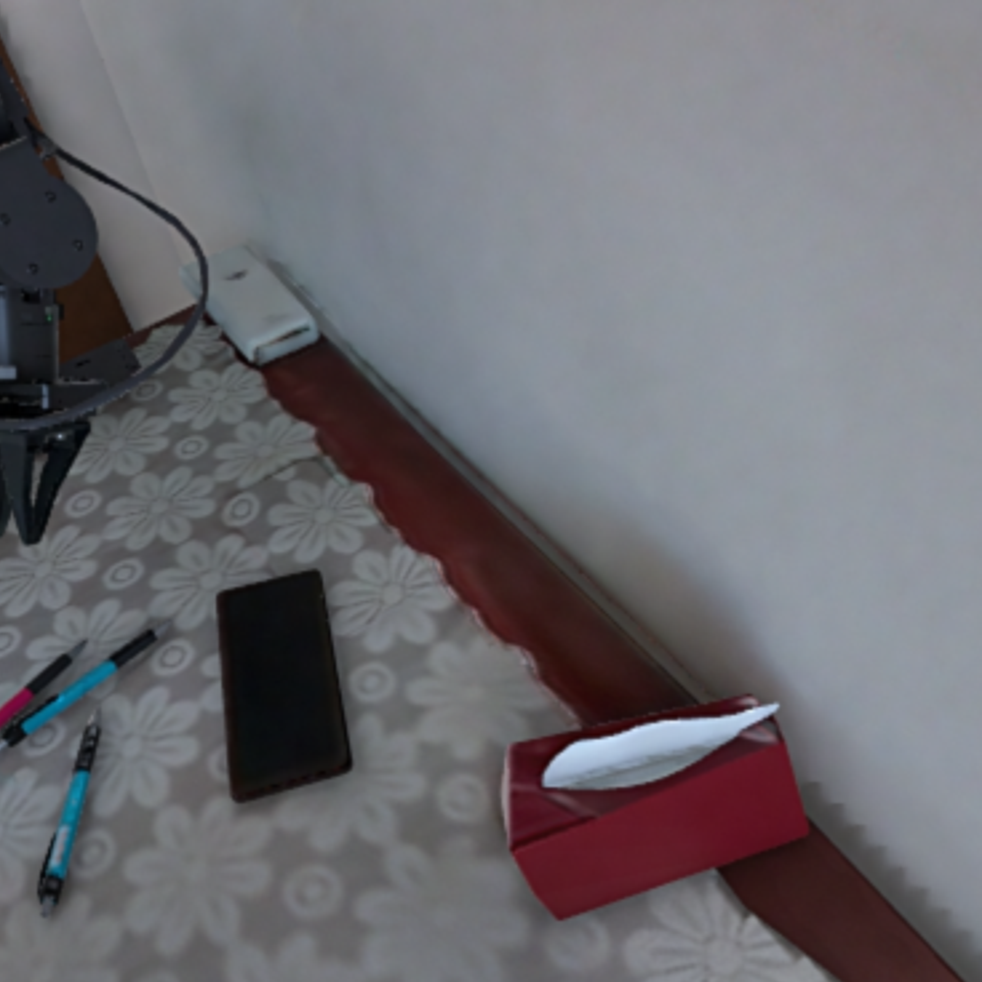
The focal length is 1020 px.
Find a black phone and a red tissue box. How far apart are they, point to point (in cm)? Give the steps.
Black phone: at (284, 716), depth: about 62.7 cm
Red tissue box: at (567, 868), depth: about 48.6 cm
Offset across the image: about 15.7 cm
Depth offset = 62.7 - 48.6 = 14.1 cm
Total distance = sqrt(offset across the image^2 + depth offset^2) = sqrt(15.7^2 + 14.1^2) = 21.1 cm
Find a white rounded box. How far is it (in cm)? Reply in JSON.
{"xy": [249, 313], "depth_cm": 93.0}
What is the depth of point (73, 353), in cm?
231.9
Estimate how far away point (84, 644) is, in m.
0.707
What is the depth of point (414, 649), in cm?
65.4
